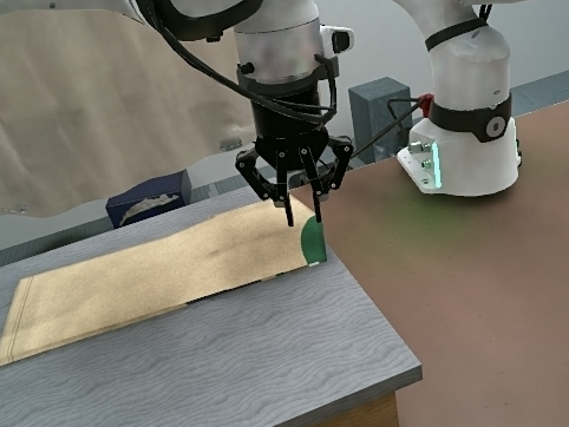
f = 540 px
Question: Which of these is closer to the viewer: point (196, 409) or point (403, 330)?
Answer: point (196, 409)

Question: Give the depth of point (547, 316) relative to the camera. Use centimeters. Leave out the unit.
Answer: 64.0

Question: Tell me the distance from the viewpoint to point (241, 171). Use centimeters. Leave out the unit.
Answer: 60.9

